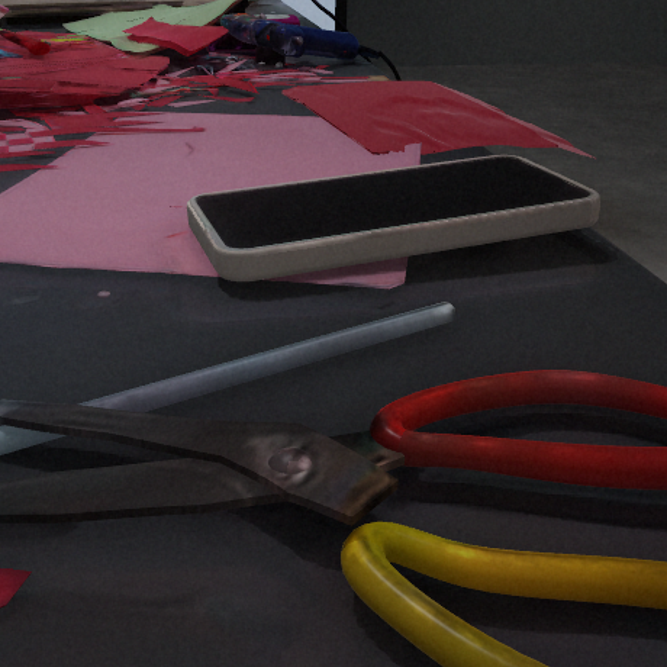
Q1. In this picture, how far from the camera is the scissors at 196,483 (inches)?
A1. about 8.2 inches

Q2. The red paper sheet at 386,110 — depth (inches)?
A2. about 24.3 inches

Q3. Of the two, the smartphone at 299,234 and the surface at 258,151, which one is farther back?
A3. the surface at 258,151

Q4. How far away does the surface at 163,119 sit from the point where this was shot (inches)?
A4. about 23.3 inches

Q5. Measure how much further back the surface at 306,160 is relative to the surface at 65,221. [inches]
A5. about 4.0 inches

